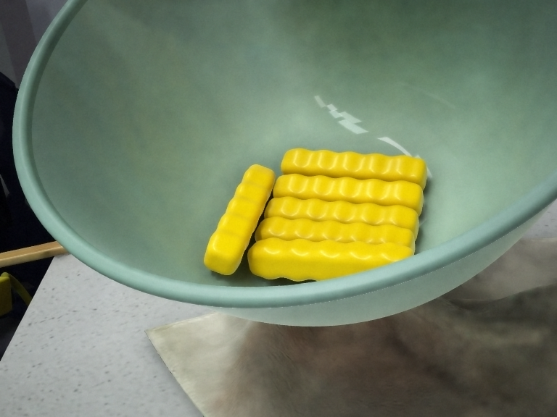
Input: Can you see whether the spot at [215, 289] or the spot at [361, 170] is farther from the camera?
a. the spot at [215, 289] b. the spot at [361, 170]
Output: b
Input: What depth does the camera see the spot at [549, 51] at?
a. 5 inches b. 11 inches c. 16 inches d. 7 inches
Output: d
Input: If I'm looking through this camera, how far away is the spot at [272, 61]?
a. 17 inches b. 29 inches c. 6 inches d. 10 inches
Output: d
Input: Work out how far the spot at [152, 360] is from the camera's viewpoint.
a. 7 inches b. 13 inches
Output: b
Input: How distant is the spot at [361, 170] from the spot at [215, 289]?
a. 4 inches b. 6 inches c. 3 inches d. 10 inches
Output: a
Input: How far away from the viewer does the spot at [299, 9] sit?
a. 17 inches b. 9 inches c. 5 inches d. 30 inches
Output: b
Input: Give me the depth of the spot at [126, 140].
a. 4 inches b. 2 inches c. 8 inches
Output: c
